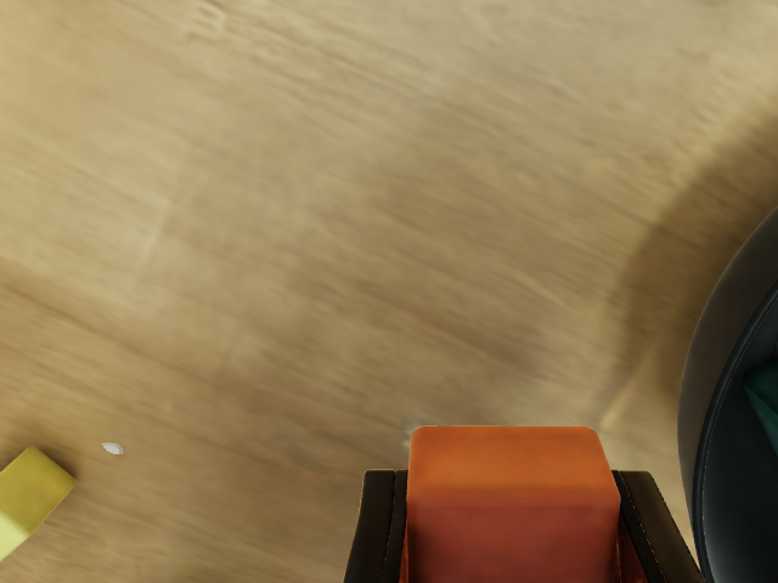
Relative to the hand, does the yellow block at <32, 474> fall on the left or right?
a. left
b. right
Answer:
a.
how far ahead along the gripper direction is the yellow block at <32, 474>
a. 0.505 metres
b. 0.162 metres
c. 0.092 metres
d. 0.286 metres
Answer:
c.
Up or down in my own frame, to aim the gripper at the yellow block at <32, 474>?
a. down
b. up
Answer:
a.
